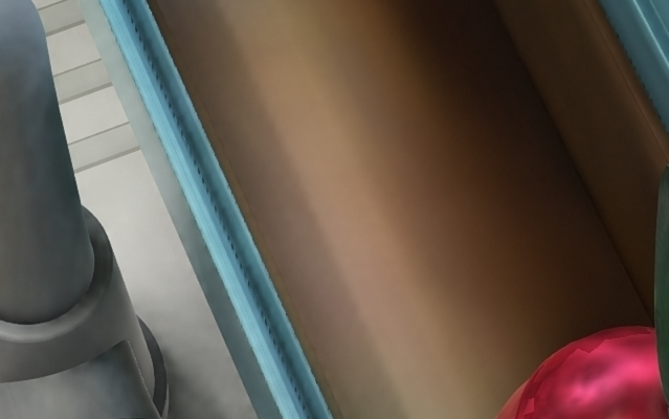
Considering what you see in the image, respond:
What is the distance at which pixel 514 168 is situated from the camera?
59.9 cm

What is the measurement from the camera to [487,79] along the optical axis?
1.993 ft

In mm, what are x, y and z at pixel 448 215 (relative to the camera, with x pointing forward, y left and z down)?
(594, -22, 1)

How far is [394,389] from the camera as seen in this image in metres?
0.58

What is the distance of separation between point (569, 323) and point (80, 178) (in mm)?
169

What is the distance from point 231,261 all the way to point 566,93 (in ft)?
0.32

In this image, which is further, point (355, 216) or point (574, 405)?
point (355, 216)

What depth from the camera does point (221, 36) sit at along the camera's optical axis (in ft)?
2.00

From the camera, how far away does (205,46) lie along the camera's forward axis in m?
0.61

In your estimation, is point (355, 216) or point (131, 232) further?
point (131, 232)

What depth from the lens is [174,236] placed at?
2.326 ft

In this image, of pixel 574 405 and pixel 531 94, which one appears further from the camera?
pixel 531 94

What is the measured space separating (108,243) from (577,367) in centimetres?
13.8

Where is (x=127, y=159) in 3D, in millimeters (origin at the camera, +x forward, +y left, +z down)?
(717, 49, -12)

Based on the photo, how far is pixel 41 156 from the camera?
0.56 metres

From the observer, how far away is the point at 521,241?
0.59 m

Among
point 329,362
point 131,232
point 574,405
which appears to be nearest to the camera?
point 574,405

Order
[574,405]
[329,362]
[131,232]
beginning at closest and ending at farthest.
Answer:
[574,405], [329,362], [131,232]

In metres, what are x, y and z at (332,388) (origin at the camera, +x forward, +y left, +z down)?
(0.578, 0.000, 0.034)

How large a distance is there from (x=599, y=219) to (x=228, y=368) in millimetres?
130

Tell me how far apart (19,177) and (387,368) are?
79mm

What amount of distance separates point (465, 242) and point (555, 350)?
2.8 centimetres

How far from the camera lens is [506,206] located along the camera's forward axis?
596mm
